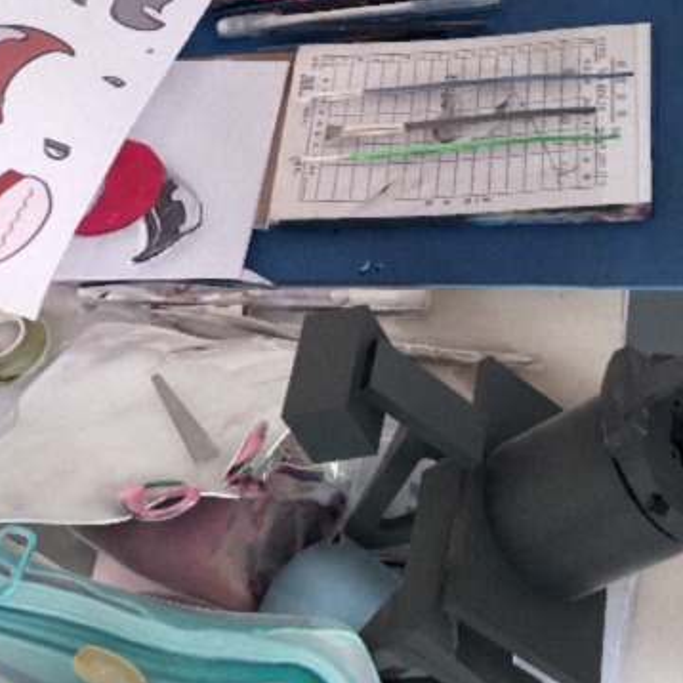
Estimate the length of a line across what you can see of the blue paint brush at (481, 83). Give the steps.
True span ≈ 15.9 cm
Edge pixels: (301, 98), (632, 72)
Span in the image = √((632 − 301)² + (98 − 72)²) = 332 px
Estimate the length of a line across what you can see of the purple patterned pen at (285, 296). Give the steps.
True span ≈ 16.2 cm
Edge pixels: (78, 290), (429, 301)
Span in the image = √((429 − 78)² + (301 − 290)²) = 351 px
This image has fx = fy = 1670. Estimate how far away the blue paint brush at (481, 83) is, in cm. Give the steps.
Depth = focal length × true span / span in the image = 1670 × 15.9 / 332 = 80.0 cm
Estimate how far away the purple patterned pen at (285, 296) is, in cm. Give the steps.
Depth = focal length × true span / span in the image = 1670 × 16.2 / 351 = 77.1 cm
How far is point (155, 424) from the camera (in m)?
0.662
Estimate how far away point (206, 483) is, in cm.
62.3
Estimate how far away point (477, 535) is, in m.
0.533
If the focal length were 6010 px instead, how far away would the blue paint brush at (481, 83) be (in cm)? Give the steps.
Depth = focal length × true span / span in the image = 6010 × 15.9 / 332 = 287.8 cm
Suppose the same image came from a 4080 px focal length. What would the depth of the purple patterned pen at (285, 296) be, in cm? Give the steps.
Depth = focal length × true span / span in the image = 4080 × 16.2 / 351 = 188.3 cm
